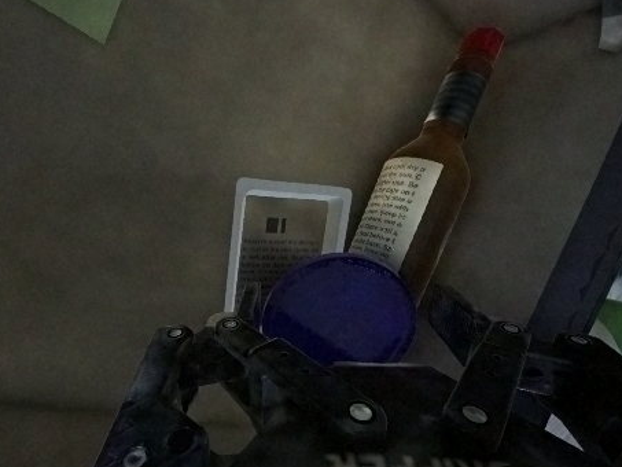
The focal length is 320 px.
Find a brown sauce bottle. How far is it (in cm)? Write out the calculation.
Pixel: (437, 177)
Edge pixels: (391, 155), (469, 187)
Apparent size = sqrt((469 - 391)**2 + (187 - 155)**2) = 84 px
Physical size ~ 4.7 cm
Depth = focal length * physical size / apparent size = 320 * 4.7 / 84 = 17.9 cm
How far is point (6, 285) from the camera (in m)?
0.145
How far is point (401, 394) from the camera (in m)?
0.086
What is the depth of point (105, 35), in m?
0.137
